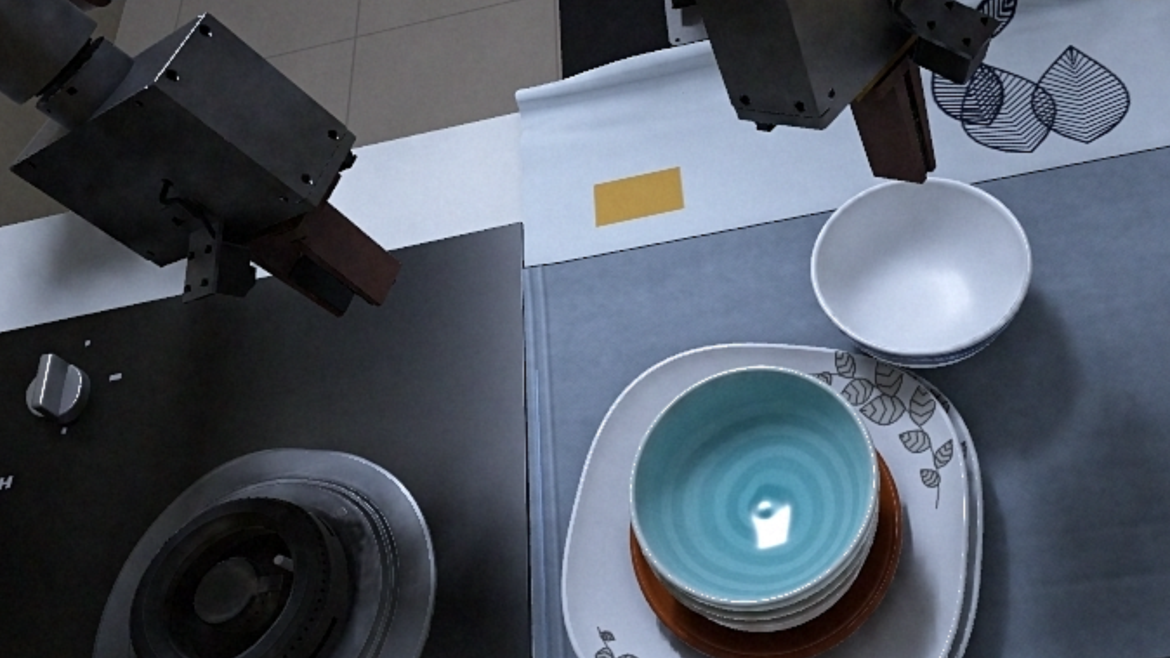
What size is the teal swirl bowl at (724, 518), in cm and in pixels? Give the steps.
Actual span ≈ 11.9 cm
Edge pixels: (664, 578), (845, 397)
Apparent span = sqrt((845 - 664)^2 + (578 - 397)^2) = 256 px
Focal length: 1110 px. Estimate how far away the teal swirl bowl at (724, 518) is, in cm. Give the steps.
Distance = focal length * actual span / apparent span = 1110 * 11.9 / 256 = 51.6 cm
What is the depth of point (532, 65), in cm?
202.1
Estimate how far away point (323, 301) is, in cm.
58.2
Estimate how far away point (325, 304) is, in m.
0.583
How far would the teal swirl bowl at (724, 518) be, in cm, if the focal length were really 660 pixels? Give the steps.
Distance = focal length * actual span / apparent span = 660 * 11.9 / 256 = 30.7 cm
